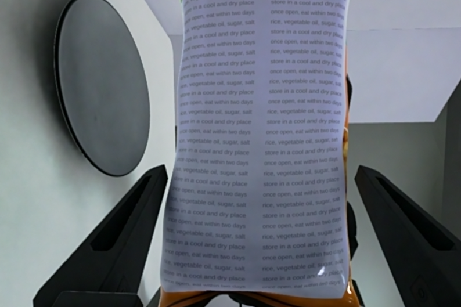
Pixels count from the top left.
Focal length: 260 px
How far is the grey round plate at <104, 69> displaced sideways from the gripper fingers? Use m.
Left by 0.197 meters
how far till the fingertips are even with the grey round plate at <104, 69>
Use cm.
Around 25.8 centimeters
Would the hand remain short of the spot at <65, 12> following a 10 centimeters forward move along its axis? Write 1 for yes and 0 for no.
1
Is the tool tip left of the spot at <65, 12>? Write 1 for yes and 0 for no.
0
